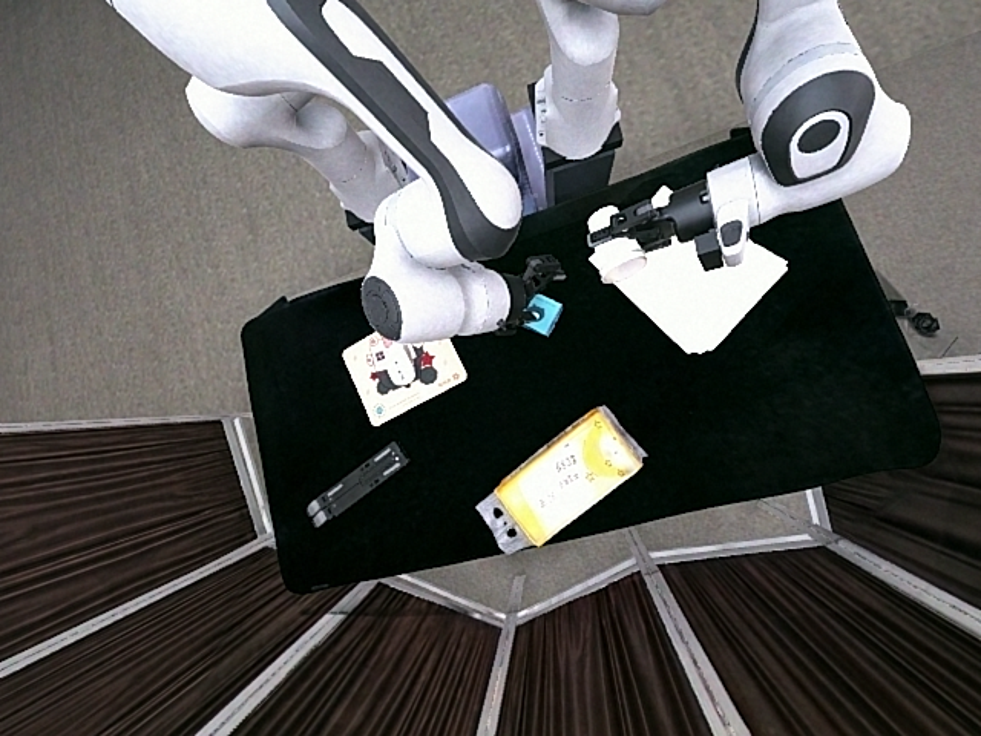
**How wide is the yellow tissue pack, so I know how far to open the claw in centimeters? Round it. Return JSON.**
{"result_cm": 14}

**What does the yellow tissue pack measure lengthwise in centimeters? Round it. Return JSON.**
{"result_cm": 34}

**Which is at less depth: the black folded laptop stand or the white paper cup located at column 616, row 247? Return JSON.**
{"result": "white paper cup"}

**How far from the white paper cup located at column 616, row 247 is the black folded laptop stand located at column 388, row 460 in centimeters? Round it. Return JSON.**
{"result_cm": 65}

**The paper cup located at column 615, row 273 and the white mouse located at column 399, row 354: which one is nearer to the camera? Return JSON.**
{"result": "paper cup"}

